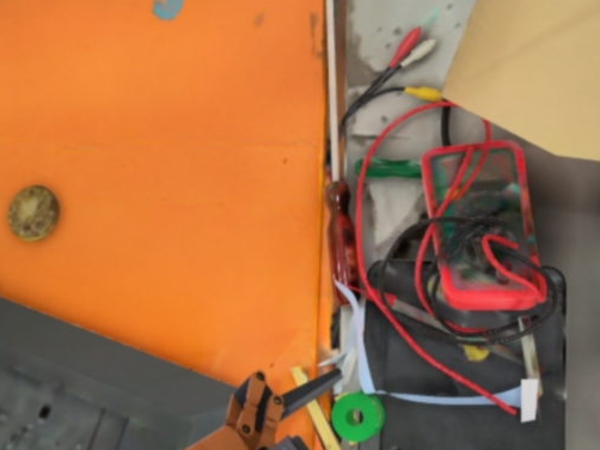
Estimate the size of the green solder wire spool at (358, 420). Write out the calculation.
Actual size: about 3.3 cm
Endpoints: (350, 393), (365, 439)
Size in the image = sqrt((365 - 350)^2 + (439 - 393)^2) = 48 px
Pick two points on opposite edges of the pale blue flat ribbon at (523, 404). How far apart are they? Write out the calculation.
Actual size: about 2.4 cm
Endpoints: (515, 387), (532, 420)
Size in the image = sqrt((532 - 515)^2 + (420 - 387)^2) = 37 px
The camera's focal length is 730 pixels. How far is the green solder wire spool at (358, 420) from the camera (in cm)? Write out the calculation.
Distance = focal length * actual size / size in the image = 730 * 3.3 / 48 = 50.2 cm
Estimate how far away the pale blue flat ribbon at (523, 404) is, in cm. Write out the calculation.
Distance = focal length * actual size / size in the image = 730 * 2.4 / 37 = 47.4 cm
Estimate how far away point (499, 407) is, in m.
0.53
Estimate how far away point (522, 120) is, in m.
0.45
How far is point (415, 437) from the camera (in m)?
0.54
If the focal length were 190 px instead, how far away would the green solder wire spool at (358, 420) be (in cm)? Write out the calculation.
Distance = focal length * actual size / size in the image = 190 * 3.3 / 48 = 13.1 cm
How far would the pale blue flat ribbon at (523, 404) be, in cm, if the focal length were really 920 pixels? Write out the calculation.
Distance = focal length * actual size / size in the image = 920 * 2.4 / 37 = 59.7 cm
